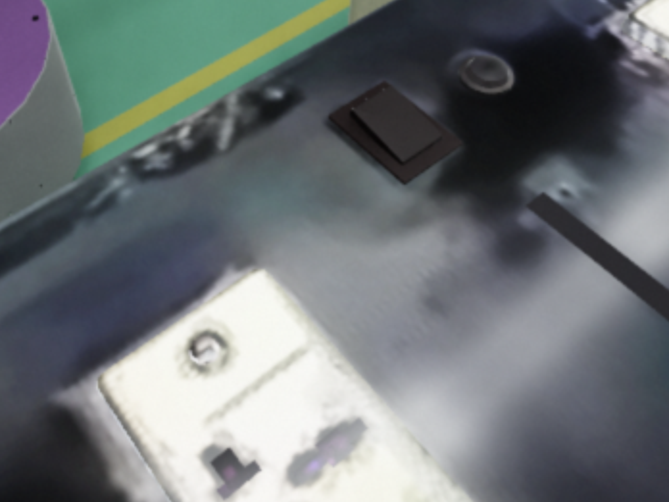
How far off is the spot at pixel (335, 320) from whoever took this picture? Don't use digits.

fifteen centimetres

Would you say the spot at pixel (433, 91) lies more than 38 centimetres from where the camera is? Yes or no?

no

Estimate the camera's range to the spot at pixel (400, 416). Don't use digits.

fourteen centimetres

Which one is farther, camera-wise: the spot at pixel (54, 237) or the spot at pixel (247, 6)?

the spot at pixel (247, 6)

